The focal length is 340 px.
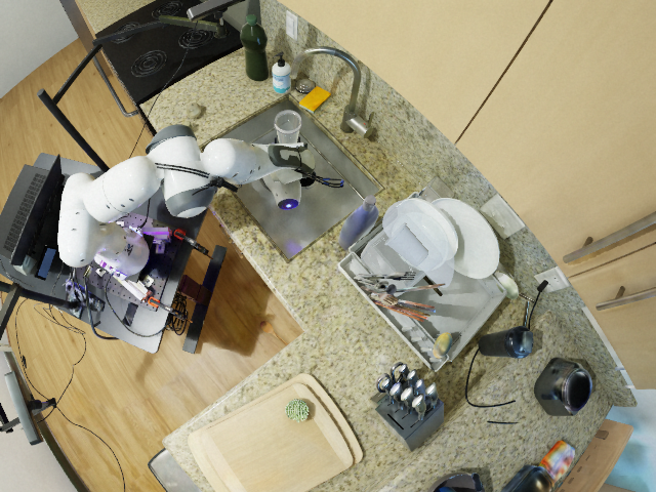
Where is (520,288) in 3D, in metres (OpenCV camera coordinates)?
(0.638, 0.141, 0.998)

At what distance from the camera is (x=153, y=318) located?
1.029 metres

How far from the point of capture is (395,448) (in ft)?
2.831

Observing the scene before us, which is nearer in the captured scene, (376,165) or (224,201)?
(224,201)

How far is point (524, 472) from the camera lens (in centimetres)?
72.0

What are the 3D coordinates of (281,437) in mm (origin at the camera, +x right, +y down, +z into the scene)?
(-128, 523, 822)

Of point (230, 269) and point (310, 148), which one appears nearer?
point (310, 148)

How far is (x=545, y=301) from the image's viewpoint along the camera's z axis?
0.917 metres

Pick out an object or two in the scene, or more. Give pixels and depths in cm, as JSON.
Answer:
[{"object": "clear container", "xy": [289, 121], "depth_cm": 123.6}, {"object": "hand soap bottle", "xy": [285, 83], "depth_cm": 114.9}, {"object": "green round scrubber", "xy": [292, 409], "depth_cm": 81.5}, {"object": "wooden cutting board", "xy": [202, 455], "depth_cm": 79.6}]

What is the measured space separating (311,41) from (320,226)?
0.680m

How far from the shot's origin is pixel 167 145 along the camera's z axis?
25.65 inches

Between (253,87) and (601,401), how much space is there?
174.5 cm

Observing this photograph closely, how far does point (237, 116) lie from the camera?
3.799 ft

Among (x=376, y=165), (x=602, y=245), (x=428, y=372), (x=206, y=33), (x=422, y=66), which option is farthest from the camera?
(x=206, y=33)

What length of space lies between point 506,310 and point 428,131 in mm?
636

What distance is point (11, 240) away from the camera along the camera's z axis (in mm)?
928

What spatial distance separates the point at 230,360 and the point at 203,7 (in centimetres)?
160.0

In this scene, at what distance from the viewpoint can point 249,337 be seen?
173.9 cm
